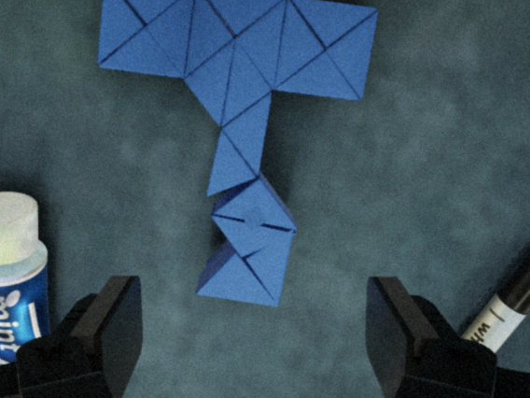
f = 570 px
required lateral move for the blue snake puzzle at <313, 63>: Right
approach-axis distance from the jaw tips to the blue snake puzzle: 72 mm
the point at <332, 122> left/right of gripper: Right
